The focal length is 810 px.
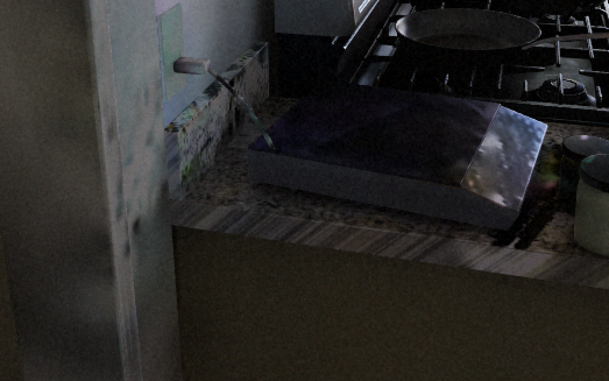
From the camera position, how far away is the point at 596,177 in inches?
36.86

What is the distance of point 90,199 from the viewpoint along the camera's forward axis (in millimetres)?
861

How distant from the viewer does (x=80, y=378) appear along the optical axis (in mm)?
985

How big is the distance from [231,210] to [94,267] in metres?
0.22

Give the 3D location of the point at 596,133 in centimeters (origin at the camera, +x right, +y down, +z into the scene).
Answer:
(45.1, -9.1, 127.4)

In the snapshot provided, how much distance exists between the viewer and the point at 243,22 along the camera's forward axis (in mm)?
1304

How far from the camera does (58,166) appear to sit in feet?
2.79

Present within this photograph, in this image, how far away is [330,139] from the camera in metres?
1.12

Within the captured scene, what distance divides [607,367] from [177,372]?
0.57 metres

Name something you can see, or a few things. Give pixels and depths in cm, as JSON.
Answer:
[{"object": "grate", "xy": [592, 115], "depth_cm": 130.2}, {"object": "pan", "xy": [440, 34], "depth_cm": 161.0}, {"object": "flat rectangular box", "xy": [496, 149], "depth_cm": 110.6}]

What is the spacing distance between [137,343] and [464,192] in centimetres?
43.0

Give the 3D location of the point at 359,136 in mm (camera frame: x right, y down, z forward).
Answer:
(75, -75, 1123)

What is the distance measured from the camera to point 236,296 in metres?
1.16

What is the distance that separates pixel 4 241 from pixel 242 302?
1.194ft

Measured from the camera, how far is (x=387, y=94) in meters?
1.26
